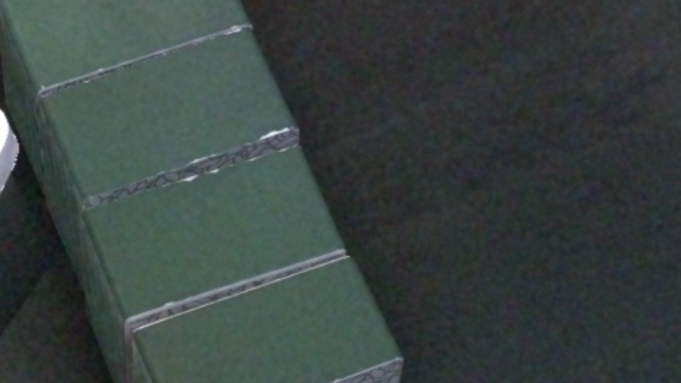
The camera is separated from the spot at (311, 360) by 48.9 cm.
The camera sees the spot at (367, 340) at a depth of 49.1 cm.
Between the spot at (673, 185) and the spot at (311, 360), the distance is 9.3 cm.
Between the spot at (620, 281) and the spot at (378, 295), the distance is 4.2 cm.
